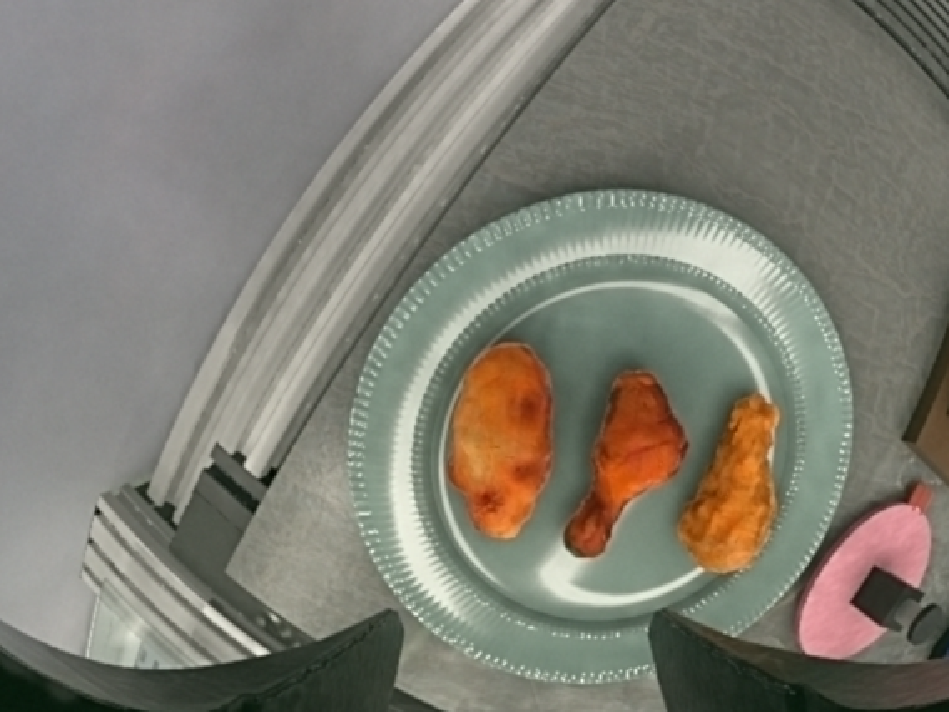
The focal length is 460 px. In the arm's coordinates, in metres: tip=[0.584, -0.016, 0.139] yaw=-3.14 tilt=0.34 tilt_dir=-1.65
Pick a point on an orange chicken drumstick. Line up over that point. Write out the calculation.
Orange chicken drumstick: pixel (630, 468)
Spot straight below the gripper: (517, 512)
Gap right in the image ≈ 0.039 m
Gap up in the image ≈ 0.019 m
Image right, in the arm's axes = (cos(yaw), sin(yaw)) = (cos(-3.14), sin(-3.14)) = (-1.000, -0.002)
Image up, in the arm's axes = (-sin(yaw), cos(yaw)) = (0.002, -1.000)
Move = gap right · image right + gap up · image up = 0.039 · (-1.000, -0.002) + 0.019 · (0.002, -1.000) = (-0.039, -0.019) m
Target = tip + move = (0.584, -0.016) + (-0.039, -0.019) = (0.545, -0.035) m
Length of the move = √((-0.039)² + (-0.019)²) = 0.043 m
Lined up before moving (within 0.02 m)? 0.043 ≥ 0.02, so no
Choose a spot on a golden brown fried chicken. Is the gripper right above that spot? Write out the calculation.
Golden brown fried chicken: pixel (739, 468)
Spot straight below the gripper: (517, 512)
Gap right in the image ≈ 0.088 m
Gap up in the image ≈ 0.012 m
Image right, in the arm's axes = (cos(yaw), sin(yaw)) = (cos(-3.14), sin(-3.14)) = (-1.000, -0.002)
Image up, in the arm's axes = (-sin(yaw), cos(yaw)) = (0.002, -1.000)
Move = gap right · image right + gap up · image up = 0.088 · (-1.000, -0.002) + 0.012 · (0.002, -1.000) = (-0.088, -0.012) m
Target = tip + move = (0.584, -0.016) + (-0.088, -0.012) = (0.496, -0.028) m
Length of the move = √((-0.088)² + (-0.012)²) = 0.089 m
Lined up (within 0.02 m)? 0.089 ≥ 0.02, so no
